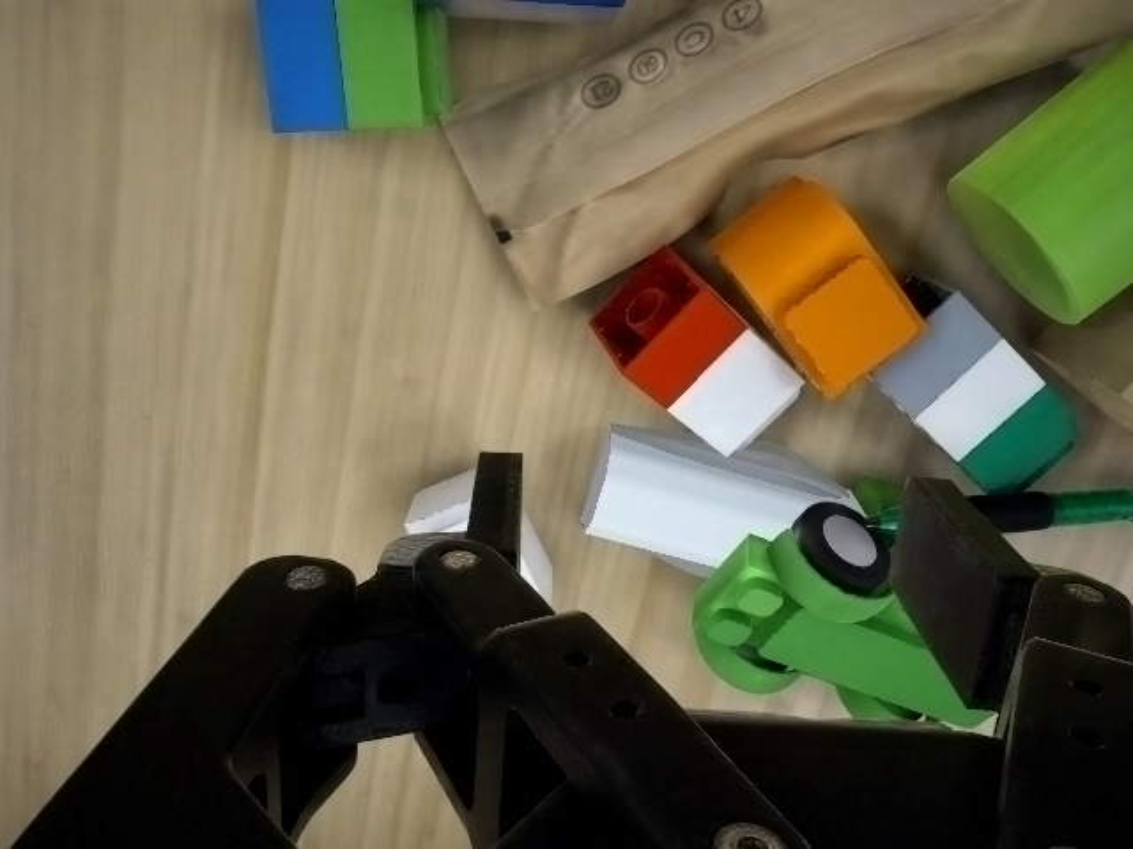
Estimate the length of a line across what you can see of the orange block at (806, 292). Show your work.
Real size ≈ 3.3 cm
Opposite edges: (766, 323), (870, 245)
Size in the image = √((870 − 766)² + (323 − 245)²) = 130 px
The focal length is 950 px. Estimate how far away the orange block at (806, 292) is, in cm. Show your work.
Distance from the camera = focal length × real size ÷ size in the image = 950 × 3.3 ÷ 130 = 24.1 cm
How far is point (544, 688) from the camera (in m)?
0.089
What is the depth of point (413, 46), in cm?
23.4
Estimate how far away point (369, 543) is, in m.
0.312
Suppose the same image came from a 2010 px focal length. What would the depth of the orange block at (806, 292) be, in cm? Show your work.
Distance from the camera = focal length × real size ÷ size in the image = 2010 × 3.3 ÷ 130 = 51.0 cm
